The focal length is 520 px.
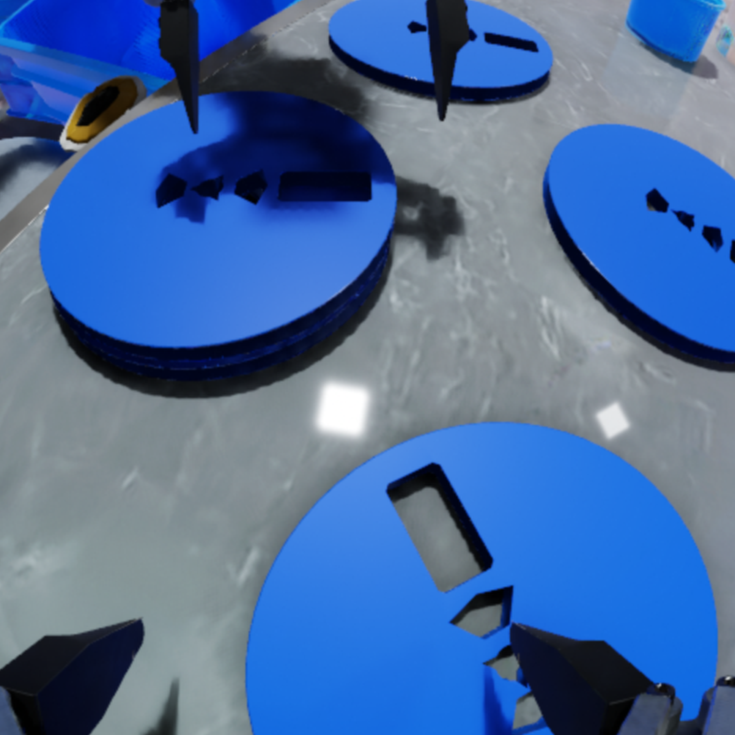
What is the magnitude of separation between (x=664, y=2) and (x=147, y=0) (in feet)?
1.52

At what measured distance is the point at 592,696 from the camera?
78 millimetres

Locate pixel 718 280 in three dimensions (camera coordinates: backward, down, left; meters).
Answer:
(-0.238, -0.046, -0.192)

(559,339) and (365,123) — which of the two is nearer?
(559,339)

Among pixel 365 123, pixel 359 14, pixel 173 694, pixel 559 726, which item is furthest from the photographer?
pixel 359 14

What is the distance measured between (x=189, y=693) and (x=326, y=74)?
36.5 centimetres

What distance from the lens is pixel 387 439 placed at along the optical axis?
20.2cm

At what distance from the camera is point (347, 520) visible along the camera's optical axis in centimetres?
17.4

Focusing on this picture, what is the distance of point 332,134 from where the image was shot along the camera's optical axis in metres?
0.25

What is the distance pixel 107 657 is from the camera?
9.9cm

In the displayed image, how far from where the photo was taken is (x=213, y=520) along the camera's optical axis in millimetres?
183

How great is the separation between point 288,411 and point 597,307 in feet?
0.51

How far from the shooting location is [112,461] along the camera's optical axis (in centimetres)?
19.0

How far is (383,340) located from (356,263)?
0.04 metres

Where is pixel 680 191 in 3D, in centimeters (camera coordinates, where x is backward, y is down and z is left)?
(-27.2, -10.7, -19.6)

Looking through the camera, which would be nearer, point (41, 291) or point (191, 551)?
point (191, 551)

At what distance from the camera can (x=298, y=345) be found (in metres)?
0.22
